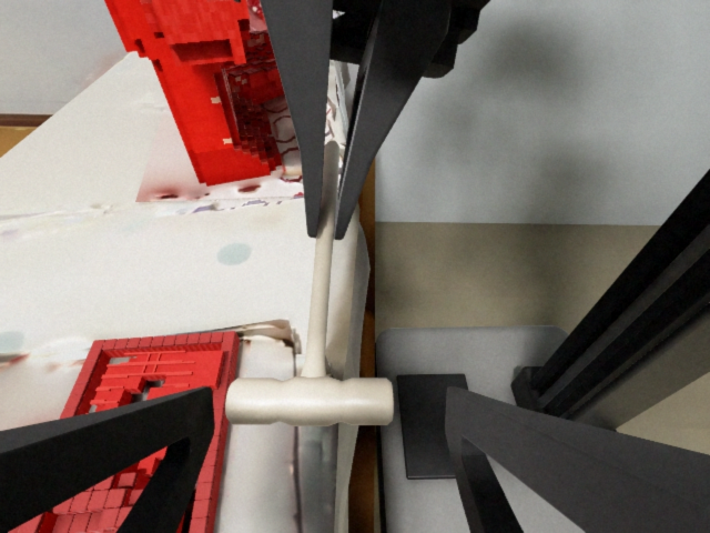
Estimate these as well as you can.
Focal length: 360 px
How big is the sideways gap from the hand to the surface at (249, 197), and which way? (in cm) Format: JSON Positive means right. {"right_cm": -9.5}
how much to nudge the hand left or right for the surface at (181, 272)
(in cm) Format: JSON Count right as positive. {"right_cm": -13.0}
Are my fingertips within 60 centimeters of the surface at (204, 234)? Format: JSON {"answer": true}
Teleop check — nudging the hand 37 centimeters forward, would it still be short of the surface at (181, 272)? Format: JSON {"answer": false}
